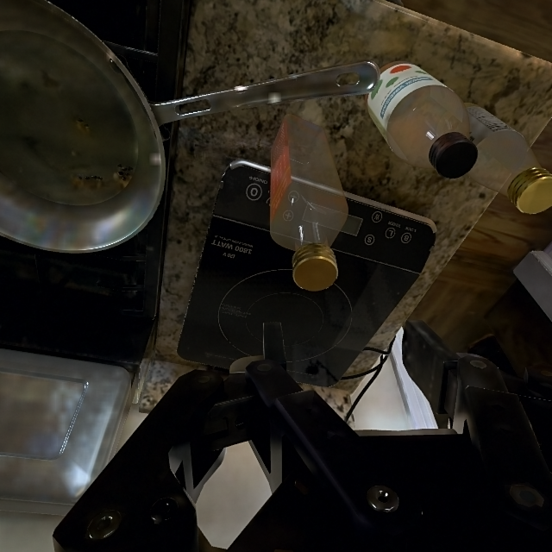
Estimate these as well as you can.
### How far in front of the tool tip does the vinegar bottle near <303, 220> sit along the gripper's axis, ignoring sideways offset?
[A] 13 centimeters
[B] 9 centimeters
[C] 6 centimeters
[D] 4 centimeters
A

### For a straight-on approach to the silver frying pan near <55, 125>, what lateral and vertical repositioning does the gripper need first?
[A] 26 centimeters to the right / 12 centimeters up
[B] 26 centimeters to the left / 12 centimeters up
[C] 26 centimeters to the right / 12 centimeters down
[D] 26 centimeters to the left / 12 centimeters down
B

### The vinegar bottle near <303, 220> - up or down from the gripper's centerline in the wrist image?
[A] down
[B] up
B

### What's the planar correction from the current tool axis to the spot at pixel <528, 188>?
[A] 18 centimeters to the left / 6 centimeters down
[B] 18 centimeters to the right / 6 centimeters down
[C] 18 centimeters to the right / 6 centimeters up
[D] 18 centimeters to the left / 6 centimeters up
C

### Distance the end effector must still advance to draw even with the silver frying pan near <55, 125>?
[A] 29 centimeters
[B] 99 centimeters
[C] 54 centimeters
[D] 184 centimeters
A

### Looking at the image, how far left or right of the fingertips is the stovetop near <157, 234>?
[A] 18 centimeters to the right
[B] 18 centimeters to the left
B

